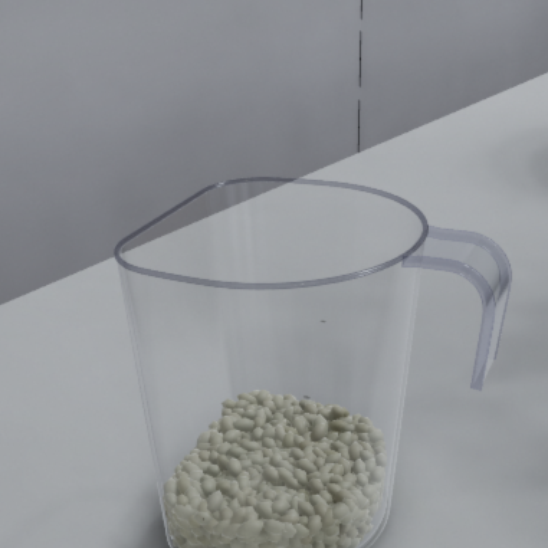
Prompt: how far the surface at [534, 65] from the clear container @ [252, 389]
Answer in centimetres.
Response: 74.7

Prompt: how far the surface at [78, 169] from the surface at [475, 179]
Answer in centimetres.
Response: 21.3

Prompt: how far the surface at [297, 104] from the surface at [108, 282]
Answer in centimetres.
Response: 23.7

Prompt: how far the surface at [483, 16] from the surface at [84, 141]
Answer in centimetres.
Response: 43.2

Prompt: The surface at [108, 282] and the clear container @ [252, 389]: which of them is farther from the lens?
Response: surface at [108, 282]

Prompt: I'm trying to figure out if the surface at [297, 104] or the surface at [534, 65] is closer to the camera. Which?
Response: surface at [297, 104]

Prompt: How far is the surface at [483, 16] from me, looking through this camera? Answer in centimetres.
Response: 75.1

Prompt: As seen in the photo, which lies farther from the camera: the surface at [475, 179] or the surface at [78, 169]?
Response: surface at [475, 179]

